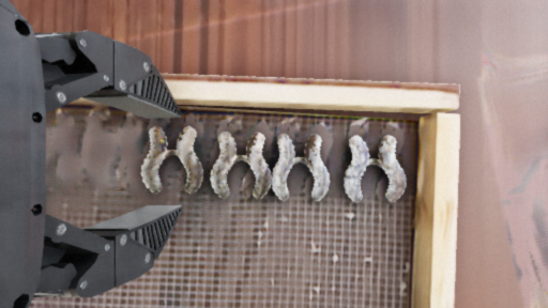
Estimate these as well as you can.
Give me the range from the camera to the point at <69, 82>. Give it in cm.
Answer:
9.4 centimeters
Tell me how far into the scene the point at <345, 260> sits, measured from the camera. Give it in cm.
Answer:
21.3 centimeters
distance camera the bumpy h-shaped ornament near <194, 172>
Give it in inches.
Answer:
7.9 inches
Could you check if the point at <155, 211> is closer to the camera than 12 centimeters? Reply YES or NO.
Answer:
NO
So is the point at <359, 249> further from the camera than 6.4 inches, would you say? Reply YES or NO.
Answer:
YES
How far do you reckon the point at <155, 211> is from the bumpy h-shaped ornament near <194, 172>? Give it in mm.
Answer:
41 millimeters
